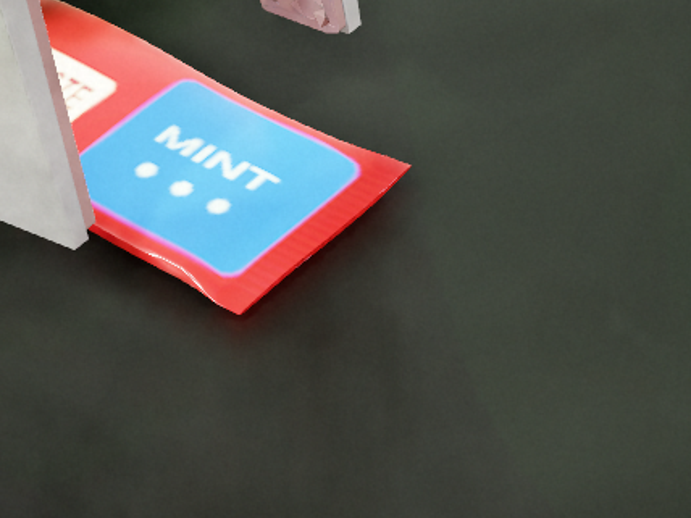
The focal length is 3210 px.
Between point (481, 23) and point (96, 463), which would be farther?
point (481, 23)

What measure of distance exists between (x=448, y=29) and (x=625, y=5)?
35mm

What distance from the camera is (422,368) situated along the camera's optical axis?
21.70 inches

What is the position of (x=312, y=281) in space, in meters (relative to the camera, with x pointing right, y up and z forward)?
(-0.006, -0.004, 0.569)

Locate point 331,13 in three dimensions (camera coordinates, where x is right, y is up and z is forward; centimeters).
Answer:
(-0.3, 4.5, 59.2)

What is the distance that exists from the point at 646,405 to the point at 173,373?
8.1cm

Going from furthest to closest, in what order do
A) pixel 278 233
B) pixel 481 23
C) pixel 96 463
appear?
pixel 481 23
pixel 278 233
pixel 96 463

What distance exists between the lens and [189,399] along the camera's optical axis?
549 mm

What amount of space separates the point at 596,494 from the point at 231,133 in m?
0.109

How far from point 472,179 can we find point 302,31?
0.056 m

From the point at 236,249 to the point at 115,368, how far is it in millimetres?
33

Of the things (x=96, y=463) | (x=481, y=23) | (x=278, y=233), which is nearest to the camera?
(x=96, y=463)

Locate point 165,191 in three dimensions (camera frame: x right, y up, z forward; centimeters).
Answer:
(-3.3, 1.2, 58.1)

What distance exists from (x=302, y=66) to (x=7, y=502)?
0.123 m

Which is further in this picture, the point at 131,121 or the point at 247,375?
the point at 131,121

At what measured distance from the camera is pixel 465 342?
1.822 ft

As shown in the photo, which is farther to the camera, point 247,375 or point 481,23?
point 481,23

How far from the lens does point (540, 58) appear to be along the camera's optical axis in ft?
2.012

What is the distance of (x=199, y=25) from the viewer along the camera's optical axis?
0.627 meters

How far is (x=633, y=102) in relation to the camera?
60.2cm

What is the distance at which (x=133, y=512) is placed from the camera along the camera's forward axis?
1.736 feet

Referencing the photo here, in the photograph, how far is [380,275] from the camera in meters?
0.570

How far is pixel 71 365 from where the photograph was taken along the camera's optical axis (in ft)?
1.825
